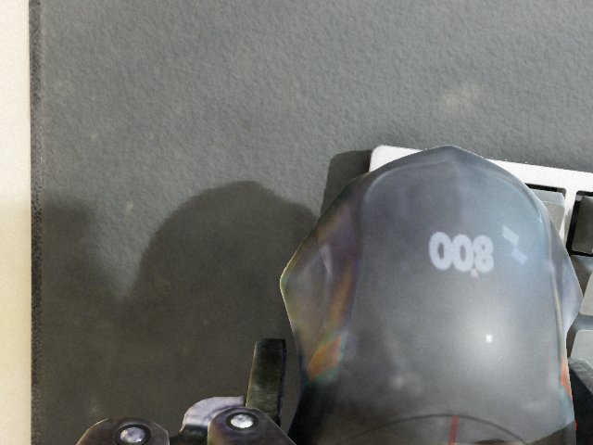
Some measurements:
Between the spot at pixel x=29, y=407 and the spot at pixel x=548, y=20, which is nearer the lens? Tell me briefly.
I'd say the spot at pixel x=548, y=20.
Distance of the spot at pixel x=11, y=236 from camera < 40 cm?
Yep.
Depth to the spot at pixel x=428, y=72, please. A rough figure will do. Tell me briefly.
Looks like 22 cm.
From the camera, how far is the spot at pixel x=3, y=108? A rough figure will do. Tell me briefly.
About 22 cm from the camera.
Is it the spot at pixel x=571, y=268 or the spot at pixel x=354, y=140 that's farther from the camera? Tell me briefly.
That would be the spot at pixel x=354, y=140.
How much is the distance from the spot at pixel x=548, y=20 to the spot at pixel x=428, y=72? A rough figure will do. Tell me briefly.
Around 4 cm, point to point.
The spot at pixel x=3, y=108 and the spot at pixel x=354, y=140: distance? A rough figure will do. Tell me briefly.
I'd say 12 cm.
